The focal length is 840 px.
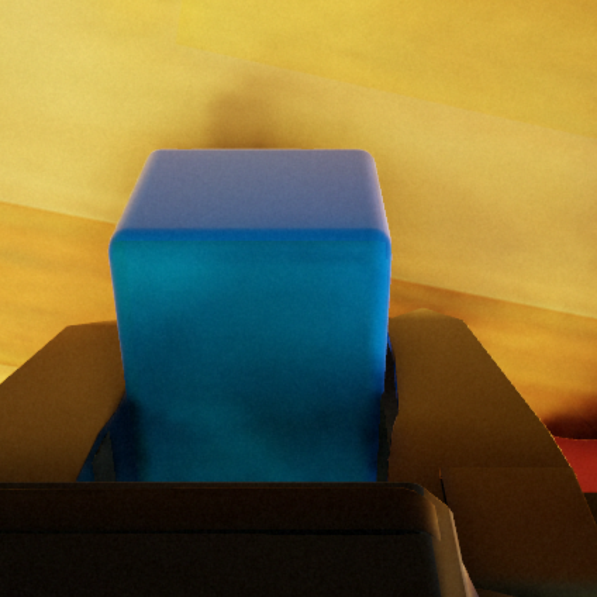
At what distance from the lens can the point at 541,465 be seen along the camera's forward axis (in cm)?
8.1

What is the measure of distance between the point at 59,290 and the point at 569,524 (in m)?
0.090

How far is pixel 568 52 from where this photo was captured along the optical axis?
4.58 inches

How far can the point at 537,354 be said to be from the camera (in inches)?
5.59

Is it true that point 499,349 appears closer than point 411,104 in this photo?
No

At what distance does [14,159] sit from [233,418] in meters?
0.056

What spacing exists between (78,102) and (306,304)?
5.4cm

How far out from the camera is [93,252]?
0.432ft

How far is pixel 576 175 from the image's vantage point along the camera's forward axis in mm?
126

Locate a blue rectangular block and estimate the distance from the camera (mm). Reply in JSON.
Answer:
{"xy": [227, 296], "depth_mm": 87}

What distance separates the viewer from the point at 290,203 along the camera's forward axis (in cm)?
9.1

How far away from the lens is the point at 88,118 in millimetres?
121

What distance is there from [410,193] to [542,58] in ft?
0.087

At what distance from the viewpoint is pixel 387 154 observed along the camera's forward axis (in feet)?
0.406

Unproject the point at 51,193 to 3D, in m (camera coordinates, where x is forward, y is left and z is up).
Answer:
(0.127, 0.037, 0.016)

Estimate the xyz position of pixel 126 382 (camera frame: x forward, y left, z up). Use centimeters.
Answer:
(9.3, 1.9, -0.9)

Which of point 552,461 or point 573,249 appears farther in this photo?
point 573,249
